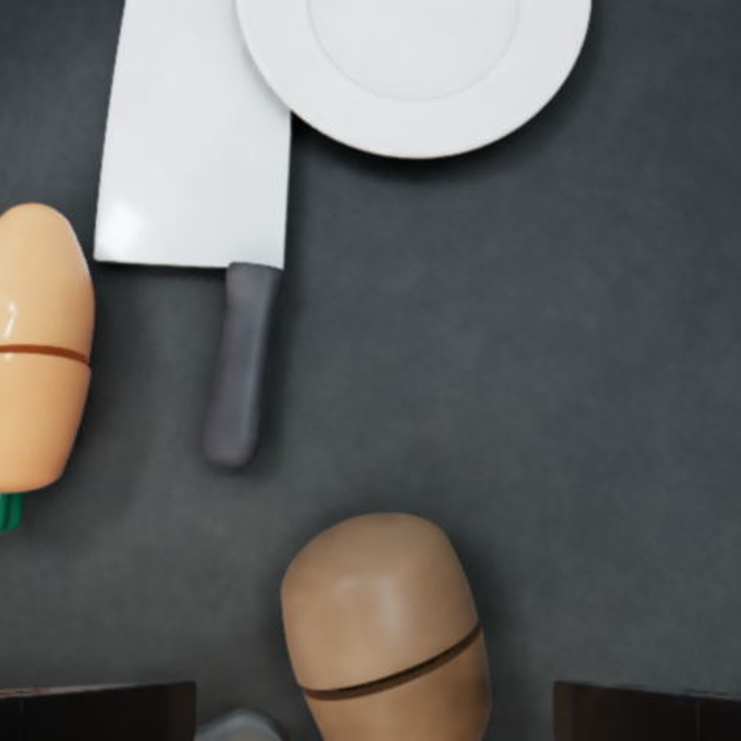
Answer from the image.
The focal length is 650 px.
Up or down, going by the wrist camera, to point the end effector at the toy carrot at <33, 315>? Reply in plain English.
Go up to aim at the toy carrot at <33, 315>.
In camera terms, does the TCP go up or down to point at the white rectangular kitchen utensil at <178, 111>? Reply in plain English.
Go up to aim at the white rectangular kitchen utensil at <178, 111>.
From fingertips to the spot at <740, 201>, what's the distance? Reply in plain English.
About 16.6 cm.
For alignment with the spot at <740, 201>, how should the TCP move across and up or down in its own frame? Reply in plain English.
To line the gripper up with the spot at <740, 201> in its own frame, it should move 10.3 cm to the right and 11.5 cm up.
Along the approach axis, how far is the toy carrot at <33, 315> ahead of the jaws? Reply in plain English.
2.6 cm ahead.
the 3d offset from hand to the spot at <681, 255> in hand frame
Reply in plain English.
That's 8.6 cm to the right, 10.0 cm up and 5.8 cm forward.
